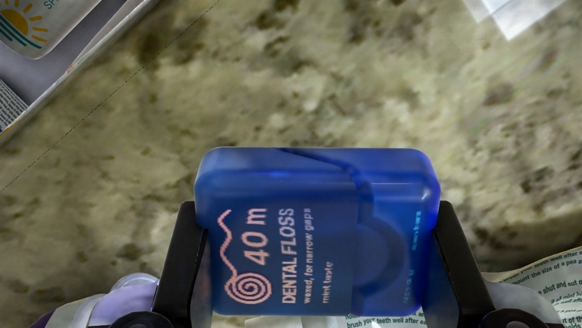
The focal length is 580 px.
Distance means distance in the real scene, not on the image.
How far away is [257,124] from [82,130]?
2.19 inches

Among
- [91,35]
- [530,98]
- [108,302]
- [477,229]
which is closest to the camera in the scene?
[108,302]

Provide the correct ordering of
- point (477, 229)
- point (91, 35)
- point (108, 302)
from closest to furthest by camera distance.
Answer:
1. point (108, 302)
2. point (477, 229)
3. point (91, 35)

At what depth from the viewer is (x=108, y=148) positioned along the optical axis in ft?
0.609

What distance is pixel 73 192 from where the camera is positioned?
0.193 m

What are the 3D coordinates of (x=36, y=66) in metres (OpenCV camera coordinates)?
(-0.134, -0.051, 0.303)

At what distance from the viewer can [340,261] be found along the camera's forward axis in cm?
12.5

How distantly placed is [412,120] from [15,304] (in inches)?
6.33

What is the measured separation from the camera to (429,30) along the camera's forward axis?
167 millimetres

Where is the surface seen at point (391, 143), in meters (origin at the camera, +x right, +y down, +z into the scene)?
(0.032, -0.006, 0.185)

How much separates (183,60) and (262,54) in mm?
24

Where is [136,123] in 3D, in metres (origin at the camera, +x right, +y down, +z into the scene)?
(-0.049, -0.013, 0.181)

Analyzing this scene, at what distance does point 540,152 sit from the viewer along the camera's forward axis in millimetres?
186

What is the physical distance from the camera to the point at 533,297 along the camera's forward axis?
108 millimetres

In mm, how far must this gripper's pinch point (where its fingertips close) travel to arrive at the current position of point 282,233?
21

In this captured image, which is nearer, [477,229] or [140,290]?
[140,290]

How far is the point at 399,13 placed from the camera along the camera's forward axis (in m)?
0.165

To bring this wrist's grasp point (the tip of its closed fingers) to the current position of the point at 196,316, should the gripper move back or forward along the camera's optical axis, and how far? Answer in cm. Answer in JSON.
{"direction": "back", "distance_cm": 3.3}

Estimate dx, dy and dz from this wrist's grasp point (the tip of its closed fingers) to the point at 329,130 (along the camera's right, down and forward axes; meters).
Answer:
(0.006, -0.025, 0.041)

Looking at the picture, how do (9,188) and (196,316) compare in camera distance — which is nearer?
(196,316)

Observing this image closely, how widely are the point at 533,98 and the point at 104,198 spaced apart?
5.59 inches

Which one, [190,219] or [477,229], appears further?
[477,229]

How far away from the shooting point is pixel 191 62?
0.564 feet

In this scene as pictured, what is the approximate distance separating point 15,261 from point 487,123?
0.557ft

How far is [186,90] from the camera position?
0.176m

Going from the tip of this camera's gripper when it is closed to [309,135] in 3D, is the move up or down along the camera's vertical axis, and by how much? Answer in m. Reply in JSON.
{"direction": "up", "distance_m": 0.024}

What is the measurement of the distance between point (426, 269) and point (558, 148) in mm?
85
